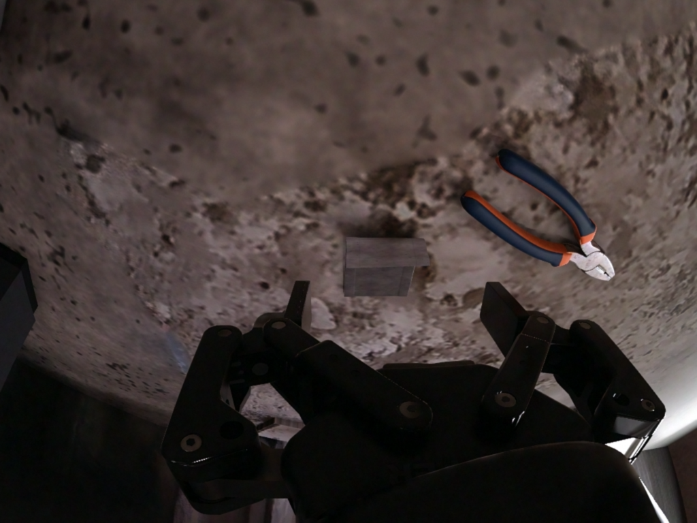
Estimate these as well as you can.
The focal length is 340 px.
Input: For the fingers to point straight at point <56, 20>, how much horizontal and vertical travel is needed in cm? A rough figure will do. Answer in a sentence.
Output: For the TCP to aim directly at point <56, 20>, the required in-plane correction is 21 centimetres left and 17 centimetres up.
Input: camera view, up or down, to get the fingers pointed at point <368, 54>
Answer in a sentence.
Output: In the wrist camera frame, the gripper points at point <368, 54> by going up.
Input: Tell me which way, left or right, the TCP should go for point <527, 94>. Answer in a sentence.
Output: To bring the tool in line with point <527, 94>, nudge it right.
Input: After a 2 centimetres push forward along its pointing axis, is the end effector still shy of point <527, 94>? (yes/no)
Output: Yes.
Input: How far off is point <368, 54> from whoever took this picture in cm? A rough figure will do. Answer in a sentence.
Output: The z-distance from the camera to point <368, 54> is 16 centimetres.
